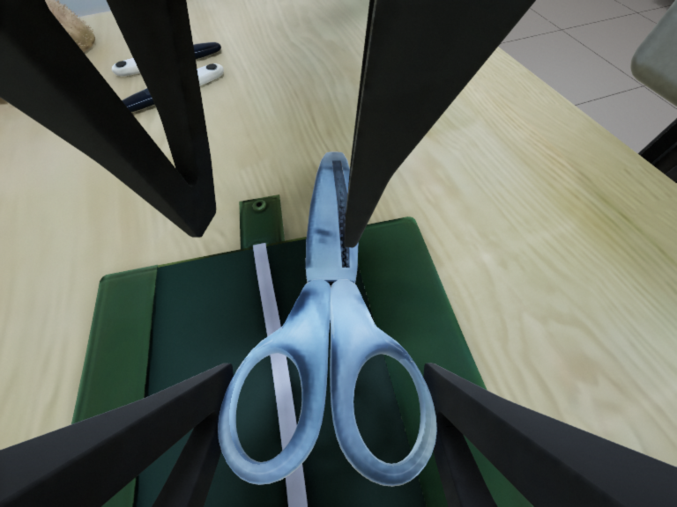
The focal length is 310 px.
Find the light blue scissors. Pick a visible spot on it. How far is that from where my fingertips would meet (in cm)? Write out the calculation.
Where the fingertips would meet: pixel (328, 380), depth ≈ 9.9 cm
Light blue scissors: pixel (297, 333), depth ≈ 9.8 cm
Forward = object depth - fingertip depth = 9.8 - 9.9 = -0.1 cm
Right of the fingertips ≈ -1.0 cm
Down from the fingertips ≈ -1.6 cm
Straight-line distance = sqrt(forward^2 + right^2 + down^2) = sqrt((-0.1)^2 + (-1.0)^2 + (-1.6)^2) = 1.9 cm
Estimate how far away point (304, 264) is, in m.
0.215
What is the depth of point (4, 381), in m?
0.179
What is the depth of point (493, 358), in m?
0.187
